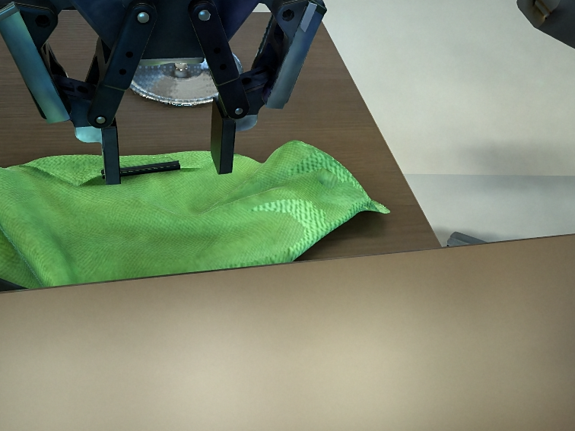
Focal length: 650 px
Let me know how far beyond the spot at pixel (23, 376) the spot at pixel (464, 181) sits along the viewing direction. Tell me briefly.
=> Looks like 141.7 centimeters.
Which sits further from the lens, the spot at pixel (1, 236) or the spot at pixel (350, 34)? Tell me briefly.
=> The spot at pixel (350, 34), by depth.
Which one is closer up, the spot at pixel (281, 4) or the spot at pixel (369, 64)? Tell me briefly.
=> It's the spot at pixel (281, 4).
